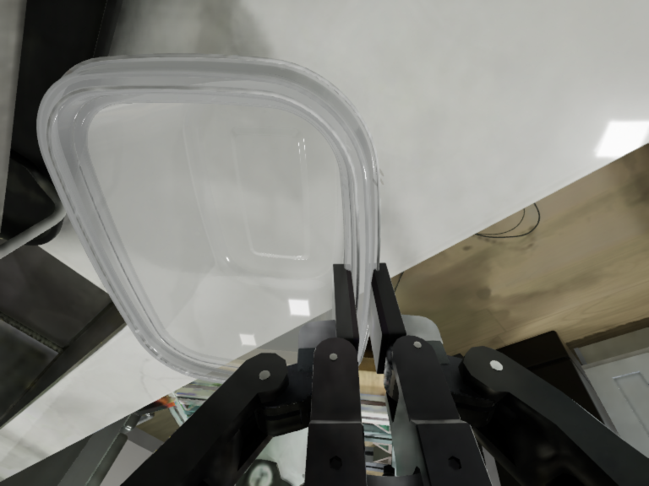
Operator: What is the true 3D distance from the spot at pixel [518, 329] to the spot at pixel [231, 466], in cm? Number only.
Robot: 169.2
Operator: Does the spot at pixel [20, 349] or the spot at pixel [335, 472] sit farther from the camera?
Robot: spot at pixel [20, 349]
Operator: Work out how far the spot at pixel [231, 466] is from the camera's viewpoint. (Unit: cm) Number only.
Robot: 8.1
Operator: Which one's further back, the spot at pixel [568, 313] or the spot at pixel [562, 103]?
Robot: spot at pixel [568, 313]
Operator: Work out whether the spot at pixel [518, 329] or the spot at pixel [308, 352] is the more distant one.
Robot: spot at pixel [518, 329]
